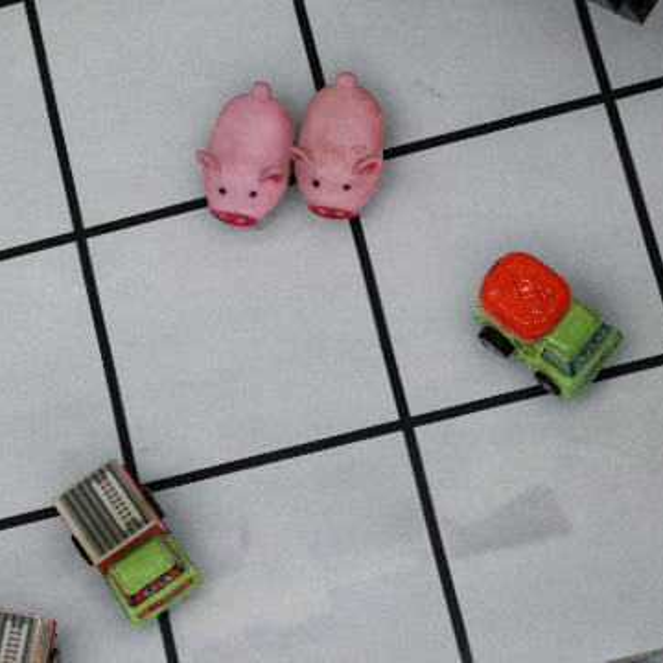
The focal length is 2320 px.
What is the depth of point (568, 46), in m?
0.850
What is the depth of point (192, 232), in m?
0.857
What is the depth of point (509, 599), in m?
0.803
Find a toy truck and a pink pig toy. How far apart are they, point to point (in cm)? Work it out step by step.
Toy truck: pixel (514, 282), depth ≈ 79.4 cm
Pink pig toy: pixel (343, 177), depth ≈ 82.7 cm
Offset across the image ≈ 6.7 cm
Depth offset = 82.7 - 79.4 = 3.3 cm
Total distance = √(offset across the image² + depth offset²) = √(6.7² + 3.3²) = 7.5 cm
